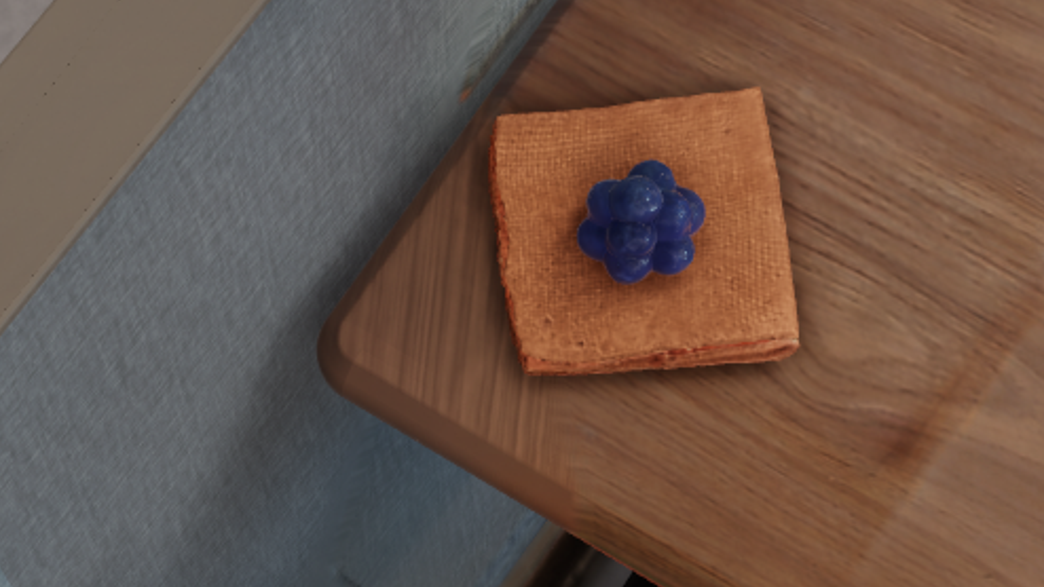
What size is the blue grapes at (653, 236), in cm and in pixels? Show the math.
Physical span ≈ 4.5 cm
Endpoints: (598, 181), (684, 267)
Span in pixels = sqrt((684 - 598)^2 + (267 - 181)^2) = 122 px
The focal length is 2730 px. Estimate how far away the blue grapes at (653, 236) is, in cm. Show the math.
Depth = focal length * physical span / span in pixels = 2730 * 4.5 / 122 = 100.7 cm
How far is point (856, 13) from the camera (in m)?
1.07
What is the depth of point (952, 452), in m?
0.99
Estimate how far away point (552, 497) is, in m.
1.00
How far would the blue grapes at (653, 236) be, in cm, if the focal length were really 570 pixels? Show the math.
Depth = focal length * physical span / span in pixels = 570 * 4.5 / 122 = 21.0 cm
